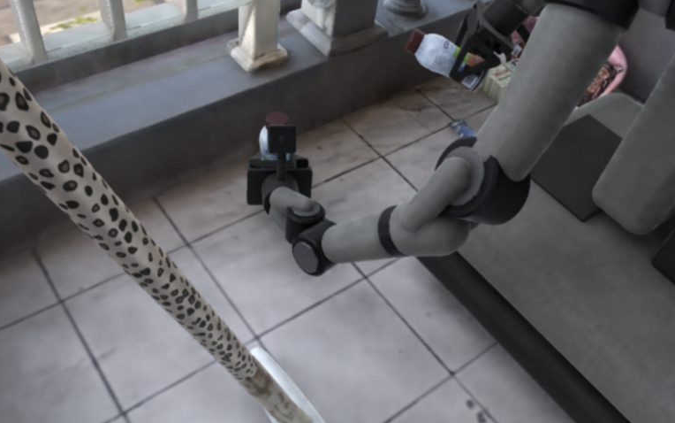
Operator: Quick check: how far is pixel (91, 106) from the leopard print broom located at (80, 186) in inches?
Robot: Approximately 30.3in.
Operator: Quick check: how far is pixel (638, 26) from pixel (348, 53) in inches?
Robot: Approximately 26.4in.
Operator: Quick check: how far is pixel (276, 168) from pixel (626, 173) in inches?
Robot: Approximately 19.7in.
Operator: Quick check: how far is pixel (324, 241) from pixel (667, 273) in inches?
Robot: Approximately 17.5in.
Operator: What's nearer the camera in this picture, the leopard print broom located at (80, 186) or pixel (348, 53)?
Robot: The leopard print broom located at (80, 186).
